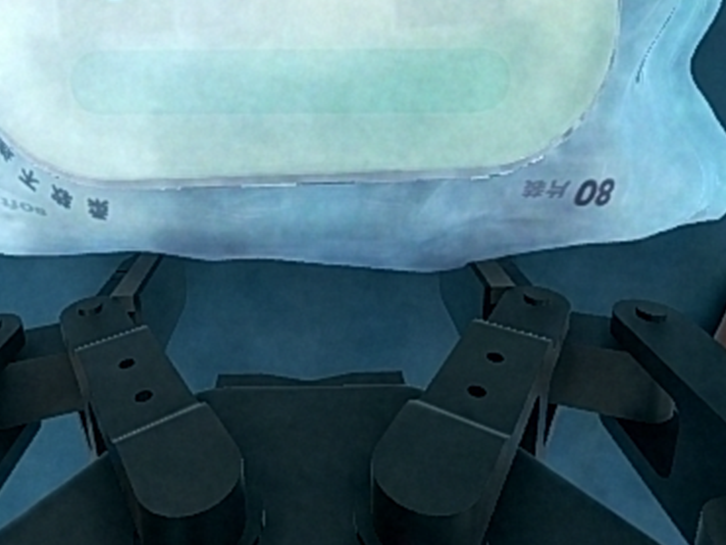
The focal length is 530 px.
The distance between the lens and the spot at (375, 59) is 86 mm.
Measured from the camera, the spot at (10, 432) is 102 mm away.
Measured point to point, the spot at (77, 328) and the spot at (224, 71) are 57 mm apart.
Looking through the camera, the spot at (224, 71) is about 83 mm away.
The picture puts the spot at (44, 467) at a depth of 188 mm.
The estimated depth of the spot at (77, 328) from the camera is 99 mm.
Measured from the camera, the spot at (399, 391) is 89 mm away.
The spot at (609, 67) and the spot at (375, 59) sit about 43 mm from each other.
